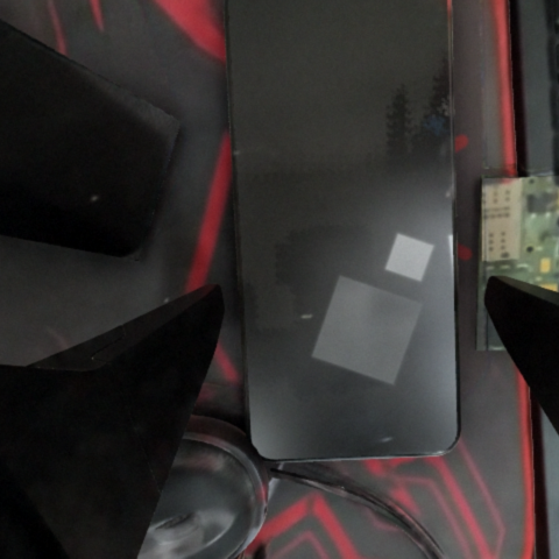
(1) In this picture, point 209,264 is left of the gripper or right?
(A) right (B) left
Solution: (B)
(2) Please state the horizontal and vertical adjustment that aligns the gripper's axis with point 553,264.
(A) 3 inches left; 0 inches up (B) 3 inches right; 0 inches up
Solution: (B)
